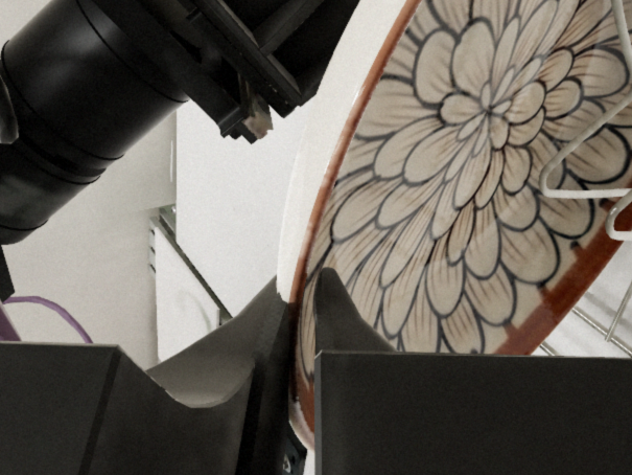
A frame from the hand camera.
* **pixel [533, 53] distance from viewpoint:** 18.9 centimetres
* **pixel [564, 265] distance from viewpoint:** 25.6 centimetres
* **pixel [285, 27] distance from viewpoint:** 22.2 centimetres
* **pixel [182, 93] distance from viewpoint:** 23.9 centimetres
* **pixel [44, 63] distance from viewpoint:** 22.4 centimetres
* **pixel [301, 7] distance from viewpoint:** 22.2 centimetres
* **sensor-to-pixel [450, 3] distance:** 15.0 centimetres
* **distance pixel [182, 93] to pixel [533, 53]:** 12.3 centimetres
